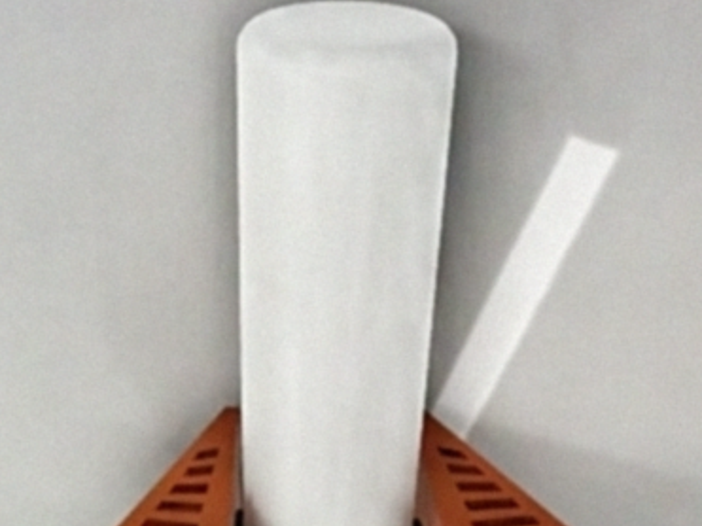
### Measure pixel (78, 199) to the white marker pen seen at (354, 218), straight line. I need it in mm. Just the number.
34

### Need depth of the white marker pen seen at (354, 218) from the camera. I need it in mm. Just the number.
82

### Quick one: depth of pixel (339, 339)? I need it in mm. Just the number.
87

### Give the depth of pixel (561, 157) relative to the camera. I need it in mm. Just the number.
104

